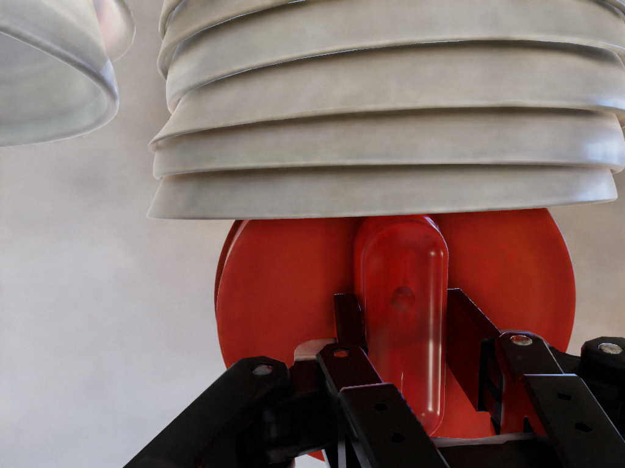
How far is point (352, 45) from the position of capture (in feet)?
0.429

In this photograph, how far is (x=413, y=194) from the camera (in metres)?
0.133

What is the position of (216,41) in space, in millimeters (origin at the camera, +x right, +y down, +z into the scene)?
(-28, -57, 154)

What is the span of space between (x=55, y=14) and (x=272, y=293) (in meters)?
0.098

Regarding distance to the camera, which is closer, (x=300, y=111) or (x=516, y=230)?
(x=300, y=111)

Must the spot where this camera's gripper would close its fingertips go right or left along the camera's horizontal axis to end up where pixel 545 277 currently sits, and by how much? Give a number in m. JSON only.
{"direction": "right", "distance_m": 0.048}

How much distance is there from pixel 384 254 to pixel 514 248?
0.150ft

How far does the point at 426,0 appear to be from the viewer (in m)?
0.132

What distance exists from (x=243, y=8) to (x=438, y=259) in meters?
0.090

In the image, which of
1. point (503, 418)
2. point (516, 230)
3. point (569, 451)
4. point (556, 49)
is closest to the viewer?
point (569, 451)

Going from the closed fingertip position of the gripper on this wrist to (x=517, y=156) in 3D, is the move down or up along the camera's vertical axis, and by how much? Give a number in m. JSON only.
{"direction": "up", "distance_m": 0.048}

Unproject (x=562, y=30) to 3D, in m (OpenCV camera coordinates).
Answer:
(0.065, -0.053, 0.135)

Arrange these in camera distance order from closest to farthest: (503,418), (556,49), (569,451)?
(569,451) < (503,418) < (556,49)

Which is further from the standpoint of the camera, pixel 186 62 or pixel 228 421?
pixel 186 62

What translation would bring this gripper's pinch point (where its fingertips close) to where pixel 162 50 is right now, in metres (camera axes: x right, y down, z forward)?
(-0.080, -0.092, 0.009)

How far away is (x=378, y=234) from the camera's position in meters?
0.148

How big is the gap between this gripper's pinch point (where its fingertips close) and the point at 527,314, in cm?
4.4

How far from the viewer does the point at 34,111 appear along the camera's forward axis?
0.615ft

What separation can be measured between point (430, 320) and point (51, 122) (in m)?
0.148

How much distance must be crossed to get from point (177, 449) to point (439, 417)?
0.100 m

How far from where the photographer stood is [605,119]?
0.156 meters

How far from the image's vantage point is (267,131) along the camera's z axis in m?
0.141

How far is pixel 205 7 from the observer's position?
0.156 meters

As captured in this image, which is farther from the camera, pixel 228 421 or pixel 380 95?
pixel 380 95

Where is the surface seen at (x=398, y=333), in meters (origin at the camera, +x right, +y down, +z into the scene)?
(0.027, 0.031, 0.162)

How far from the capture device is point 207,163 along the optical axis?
0.152m

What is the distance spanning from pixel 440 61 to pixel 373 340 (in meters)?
0.082
